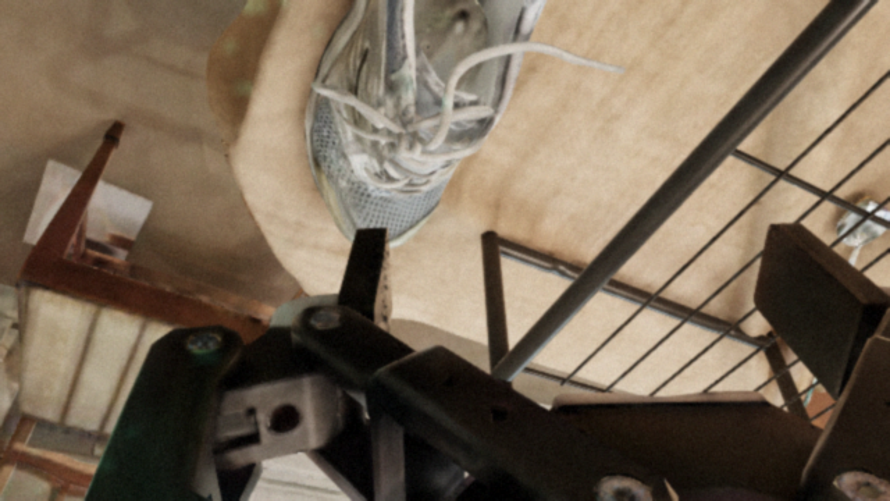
Determine the vertical component, in the gripper camera image, of the black metal shoe rack at 811,41's offset from the gripper's pointing line. Report lengths in mm. Answer in a sentence.
In the gripper frame, the vertical correction needed to align with the black metal shoe rack at 811,41 is 29 mm up.
Determine the vertical component, in the gripper camera image, of the spot at 441,273's offset from the gripper's pointing line. Report lengths in mm. Answer in a sentence.
In the gripper frame, the vertical correction needed to align with the spot at 441,273 is 191 mm down.
Determine the vertical component, in the gripper camera image, of the spot at 785,3's offset from the gripper's pointing line. Report lengths in mm. Answer in a sentence.
In the gripper frame, the vertical correction needed to align with the spot at 785,3 is 28 mm up.
Project the fingertip-to-black metal shoe rack at 811,41 vector onto the approach axis: how long is it, in mm? Answer in a sentence.
The approach-axis offset between the TCP and the black metal shoe rack at 811,41 is 130 mm.
What about the sneaker at 381,107, within 270 mm of the jaw tips? Yes or no?
Yes
Estimate the distance between the fingertips and the spot at 652,113. Report lengths in mm. Answer in a sentence.
The Euclidean distance from the gripper fingertips to the spot at 652,113 is 330 mm.
what's the side-to-side gap from the fingers to the black metal shoe rack at 811,41
Report lengths in mm. Answer in a sentence.
The sideways correction needed to align the end effector with the black metal shoe rack at 811,41 is 120 mm right.
